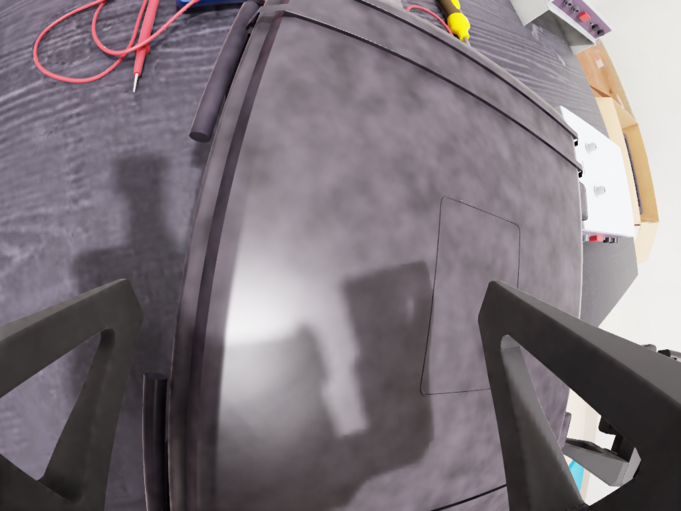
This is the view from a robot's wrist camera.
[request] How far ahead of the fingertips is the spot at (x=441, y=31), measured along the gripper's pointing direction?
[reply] Something like 10.2 cm.
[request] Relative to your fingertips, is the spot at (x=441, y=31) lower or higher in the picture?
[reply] In the picture, the spot at (x=441, y=31) appears higher than the fingertips.
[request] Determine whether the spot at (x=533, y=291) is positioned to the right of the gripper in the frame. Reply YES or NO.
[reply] YES.
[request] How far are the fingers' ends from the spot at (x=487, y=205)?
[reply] The fingertips are 8.7 cm from the spot at (x=487, y=205).
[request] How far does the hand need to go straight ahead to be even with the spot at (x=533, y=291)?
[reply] 3.9 cm more.
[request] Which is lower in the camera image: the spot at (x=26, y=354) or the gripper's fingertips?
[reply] In the camera image, the spot at (x=26, y=354) appears lower than the gripper's fingertips.
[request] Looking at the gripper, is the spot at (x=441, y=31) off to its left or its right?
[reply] Hmm, right.
